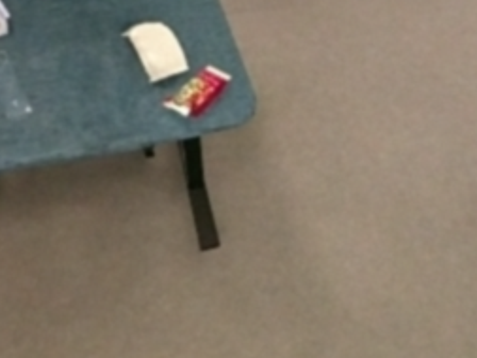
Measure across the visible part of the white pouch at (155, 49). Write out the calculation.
Real size ≈ 9.6 cm
Edge pixels: (141, 58), (175, 39)
Size in pixels = √((175 − 141)² + (58 − 39)²) = 39 px
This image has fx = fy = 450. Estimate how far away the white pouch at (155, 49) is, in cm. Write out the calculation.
Distance from the camera = focal length × real size ÷ size in pixels = 450 × 9.6 ÷ 39 = 110.8 cm
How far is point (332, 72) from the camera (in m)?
2.229
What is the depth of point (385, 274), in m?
1.582
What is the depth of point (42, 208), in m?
1.638
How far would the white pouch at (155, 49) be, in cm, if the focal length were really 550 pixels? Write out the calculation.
Distance from the camera = focal length × real size ÷ size in pixels = 550 × 9.6 ÷ 39 = 135.4 cm
